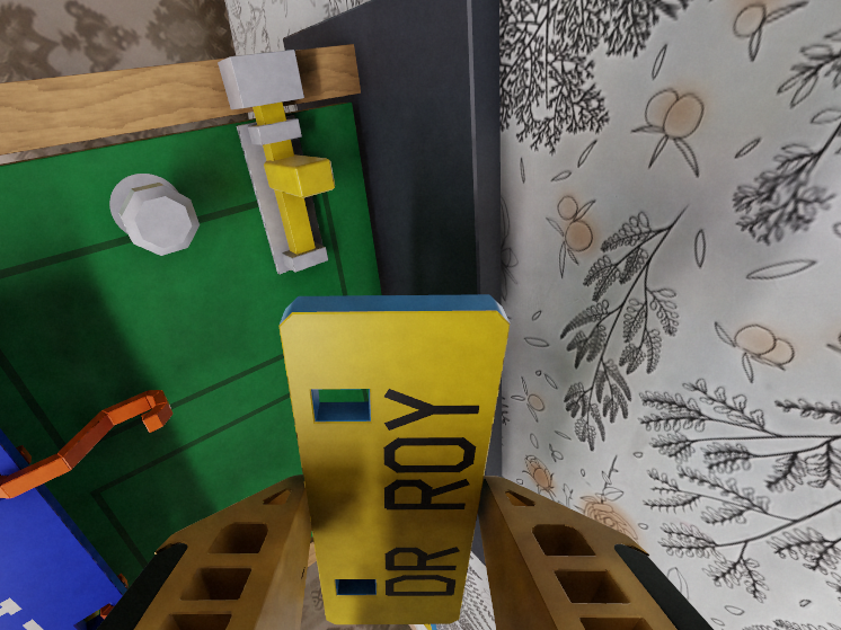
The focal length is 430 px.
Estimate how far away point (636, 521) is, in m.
0.184
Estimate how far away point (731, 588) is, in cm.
15.9
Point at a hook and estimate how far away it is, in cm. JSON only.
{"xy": [140, 406], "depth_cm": 15.9}
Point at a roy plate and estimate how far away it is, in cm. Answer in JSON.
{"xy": [370, 537], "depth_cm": 11.9}
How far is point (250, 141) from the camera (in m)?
0.180
